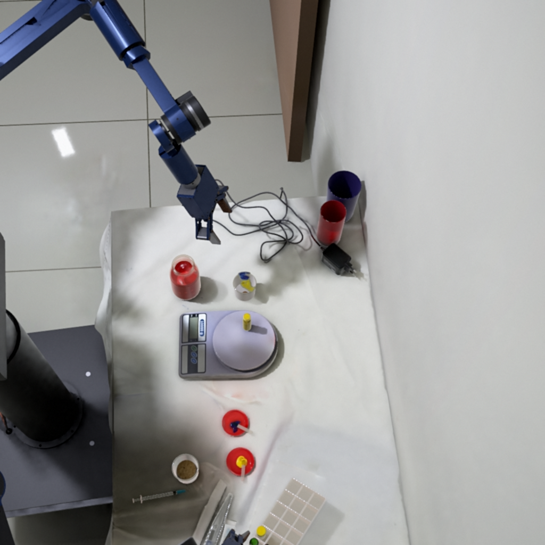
Between the red tumbler at x=336, y=216 and the white flat wrapper at x=196, y=536, what's the distance? Report lengths in feet. No need to be exact. Tell me briefly.
Answer:
Somewhere around 3 ft.
Between the black power adapter at x=333, y=254 and the lilac kitchen scale at x=223, y=333, what's the distance? Report lengths in feet. No need to be exact. Tell me briefly.
Answer:
Somewhere around 1 ft.
Between point x=348, y=81 and point x=462, y=411, what's the distance? Report lengths in feet. No need to be exact. Tell me briefly.
Answer:
Somewhere around 4 ft.
Between point x=513, y=384 and point x=133, y=522, what's the distance? Report lengths in feet. No need to be exact. Tell me briefly.
Answer:
Somewhere around 3 ft.
Between point x=529, y=285 and point x=109, y=251, what's the distance? Report lengths in feet. No need to be exact. Tell me briefly.
Answer:
Somewhere around 5 ft.
